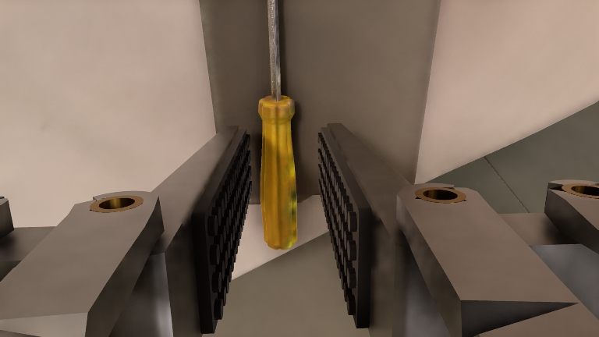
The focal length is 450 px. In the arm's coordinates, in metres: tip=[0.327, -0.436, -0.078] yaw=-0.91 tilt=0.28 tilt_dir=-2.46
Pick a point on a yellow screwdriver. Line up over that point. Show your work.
Yellow screwdriver: at (274, 219)
Where the gripper would land: (284, 143)
Offset right in the image ≈ -0.004 m
Offset up in the image ≈ -0.028 m
Image right, in the arm's axes = (cos(yaw), sin(yaw)) = (cos(-0.91), sin(-0.91)) = (0.614, -0.790)
Image up, in the arm's axes = (-sin(yaw), cos(yaw)) = (0.790, 0.614)
Move = offset right × image right + offset up × image up = -0.004 × (0.614, -0.790) + (-0.028) × (0.790, 0.614) = (-0.025, -0.014) m
Target = tip + move = (0.327, -0.436) + (-0.025, -0.014) = (0.302, -0.450) m
Length of the move = √((-0.025)² + (-0.014)²) = 0.029 m
Lined up before the move (within 0.02 m)? 0.029 ≥ 0.02, so no
